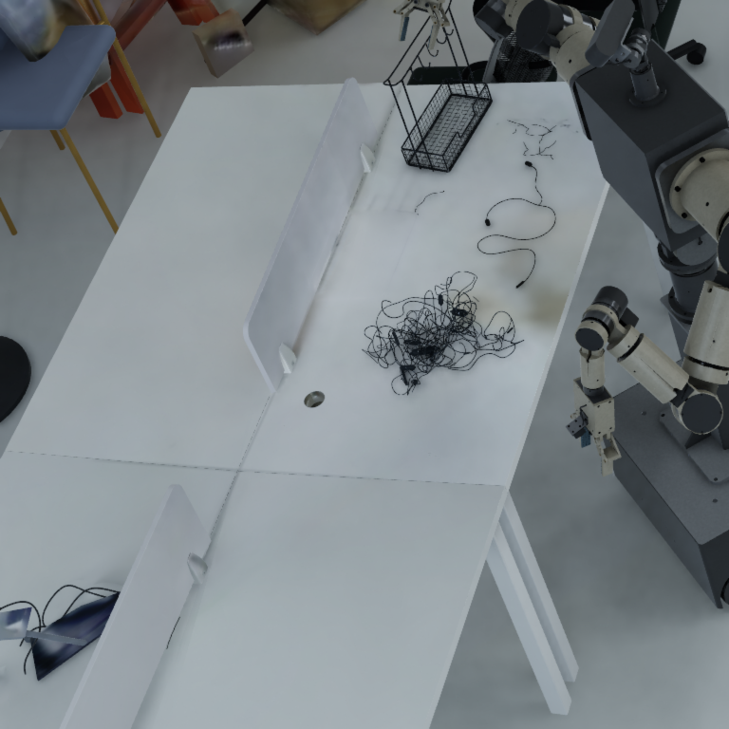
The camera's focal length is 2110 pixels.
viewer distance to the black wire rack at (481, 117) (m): 4.97
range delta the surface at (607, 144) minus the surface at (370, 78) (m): -2.29
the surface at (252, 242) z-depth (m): 4.92
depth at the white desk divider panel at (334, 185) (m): 4.81
